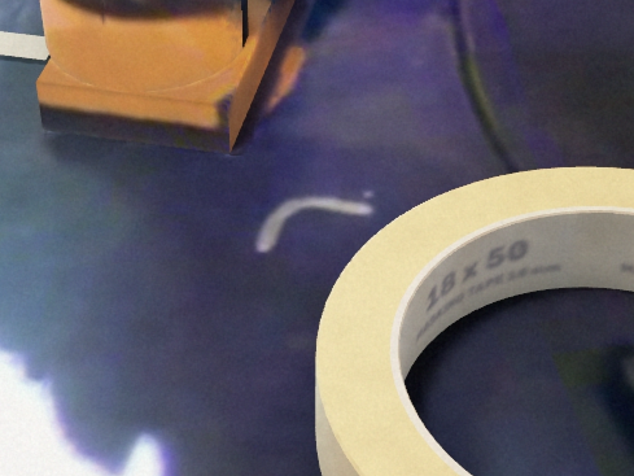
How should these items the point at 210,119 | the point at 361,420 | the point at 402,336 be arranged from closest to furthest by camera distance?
the point at 361,420 < the point at 402,336 < the point at 210,119

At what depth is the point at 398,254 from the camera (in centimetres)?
27.3

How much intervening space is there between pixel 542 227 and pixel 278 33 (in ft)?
0.338

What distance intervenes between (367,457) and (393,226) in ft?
0.186

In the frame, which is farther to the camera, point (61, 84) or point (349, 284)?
point (61, 84)

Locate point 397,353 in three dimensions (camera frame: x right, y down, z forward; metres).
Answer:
(0.014, 0.019, 0.254)

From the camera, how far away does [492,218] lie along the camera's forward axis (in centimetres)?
28.1

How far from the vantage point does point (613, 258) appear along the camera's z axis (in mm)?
290

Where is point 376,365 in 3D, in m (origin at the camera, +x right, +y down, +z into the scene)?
(0.010, 0.021, 0.252)

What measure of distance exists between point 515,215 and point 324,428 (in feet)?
0.199

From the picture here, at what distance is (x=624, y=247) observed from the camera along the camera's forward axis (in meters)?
0.288

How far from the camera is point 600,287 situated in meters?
0.295

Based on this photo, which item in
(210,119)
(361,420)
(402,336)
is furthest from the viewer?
(210,119)

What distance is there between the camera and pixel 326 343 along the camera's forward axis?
256mm

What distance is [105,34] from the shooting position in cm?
31.4

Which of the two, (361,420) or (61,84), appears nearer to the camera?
(361,420)

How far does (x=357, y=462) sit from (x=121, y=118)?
120 millimetres

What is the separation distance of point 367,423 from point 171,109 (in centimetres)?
10.6

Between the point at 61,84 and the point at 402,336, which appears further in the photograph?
the point at 61,84

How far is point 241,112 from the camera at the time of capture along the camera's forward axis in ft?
1.092

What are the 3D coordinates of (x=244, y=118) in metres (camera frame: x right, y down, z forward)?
(-0.016, -0.027, 0.336)

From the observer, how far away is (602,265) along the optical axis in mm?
291
